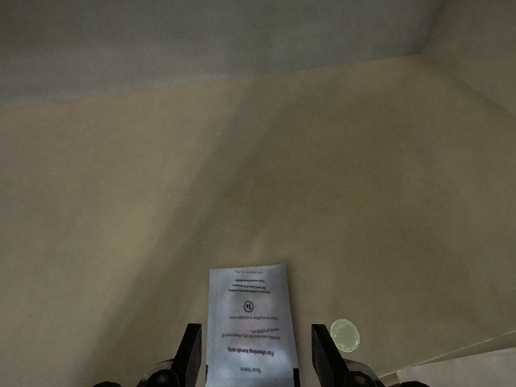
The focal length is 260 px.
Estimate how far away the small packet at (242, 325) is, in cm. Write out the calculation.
Physical size ≈ 6.2 cm
Opposite edges: (207, 325), (292, 325)
Size in the image = 292 − 207 = 85 px
Depth = focal length × physical size / size in the image = 260 × 6.2 / 85 = 19.0 cm
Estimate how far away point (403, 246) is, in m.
0.231
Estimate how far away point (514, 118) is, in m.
0.352
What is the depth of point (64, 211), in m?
0.258
